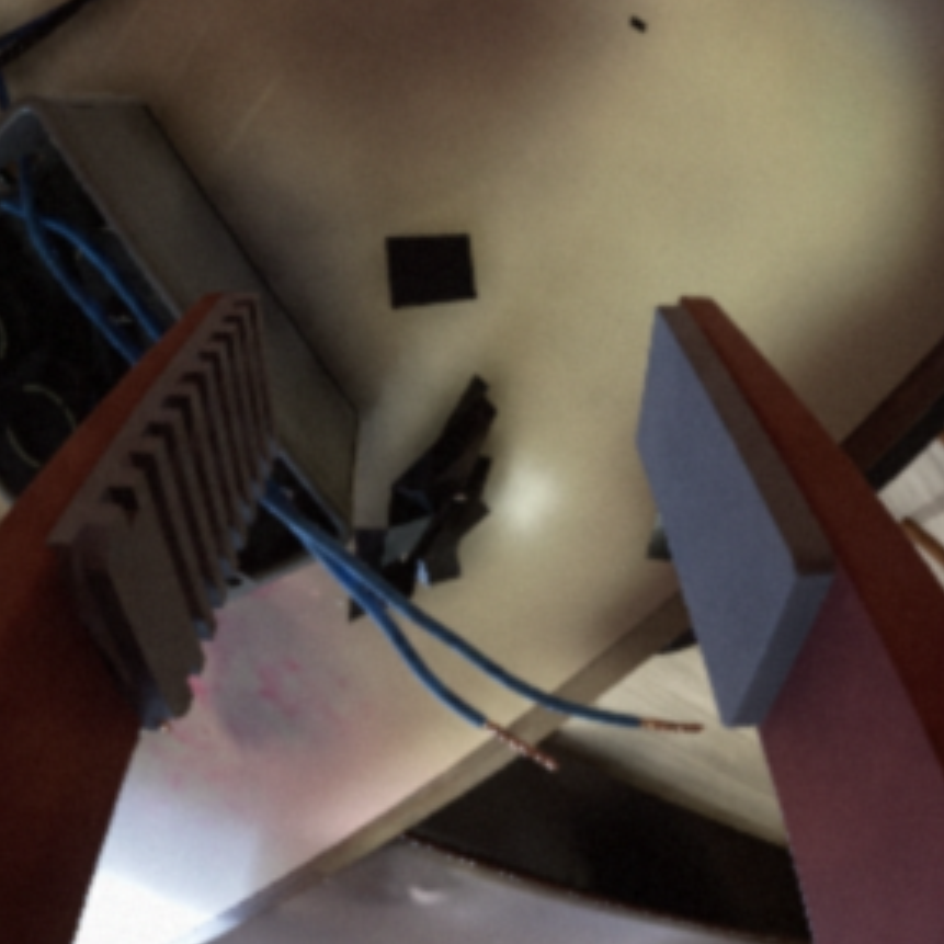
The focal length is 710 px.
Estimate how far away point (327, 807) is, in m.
0.268
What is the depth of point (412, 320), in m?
0.166
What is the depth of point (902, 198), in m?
0.150
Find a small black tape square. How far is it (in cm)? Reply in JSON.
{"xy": [409, 284], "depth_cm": 15.9}
